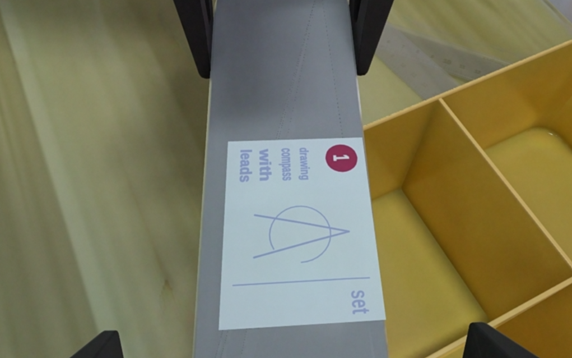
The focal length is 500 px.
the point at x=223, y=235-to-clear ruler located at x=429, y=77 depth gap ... 20 cm
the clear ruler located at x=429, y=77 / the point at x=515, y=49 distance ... 7 cm
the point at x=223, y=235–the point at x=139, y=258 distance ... 16 cm
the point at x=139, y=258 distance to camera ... 26 cm
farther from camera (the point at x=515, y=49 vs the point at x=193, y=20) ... The point at x=515, y=49
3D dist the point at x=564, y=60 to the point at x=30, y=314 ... 29 cm
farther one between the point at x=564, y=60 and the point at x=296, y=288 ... The point at x=564, y=60
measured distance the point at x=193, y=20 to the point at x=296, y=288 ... 8 cm
